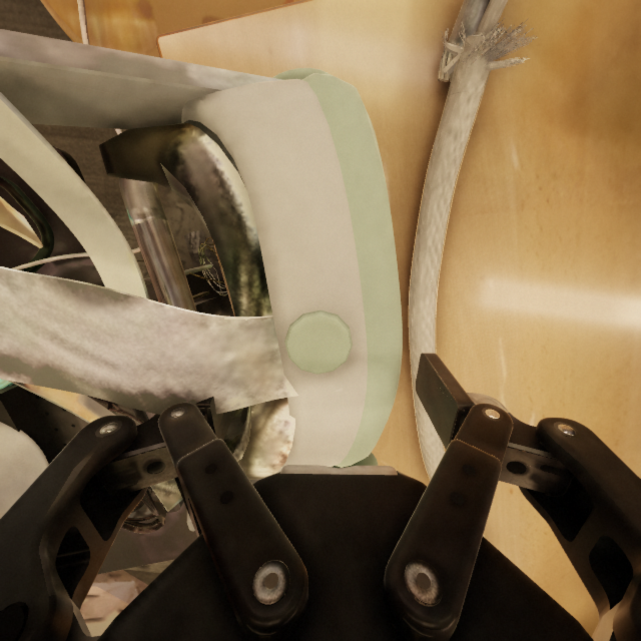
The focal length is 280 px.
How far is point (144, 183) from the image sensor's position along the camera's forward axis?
197 millimetres

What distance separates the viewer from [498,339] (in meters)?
0.20

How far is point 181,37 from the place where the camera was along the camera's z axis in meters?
0.16

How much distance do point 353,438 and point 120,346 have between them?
10.4 cm

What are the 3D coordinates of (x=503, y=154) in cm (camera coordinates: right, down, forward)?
(11.4, -10.3, 17.2)

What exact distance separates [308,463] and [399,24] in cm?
24.6

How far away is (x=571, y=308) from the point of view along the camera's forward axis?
0.20 meters

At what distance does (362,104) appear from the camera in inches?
3.60

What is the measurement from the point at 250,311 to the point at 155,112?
81 mm

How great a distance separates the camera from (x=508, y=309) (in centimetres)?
19.8

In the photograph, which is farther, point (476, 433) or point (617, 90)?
point (617, 90)

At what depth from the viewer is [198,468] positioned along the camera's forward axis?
2.55 inches

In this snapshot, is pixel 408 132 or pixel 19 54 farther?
pixel 408 132

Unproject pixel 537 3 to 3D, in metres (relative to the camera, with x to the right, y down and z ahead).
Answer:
(0.120, -0.175, 0.153)

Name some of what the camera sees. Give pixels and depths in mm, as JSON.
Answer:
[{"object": "white vr headset", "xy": [64, 344], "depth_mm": 86}, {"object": "grey white rope", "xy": [476, 48], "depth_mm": 136}]

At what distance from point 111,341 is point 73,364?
0.02m

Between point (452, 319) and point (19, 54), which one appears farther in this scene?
point (452, 319)

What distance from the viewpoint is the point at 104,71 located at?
79 millimetres
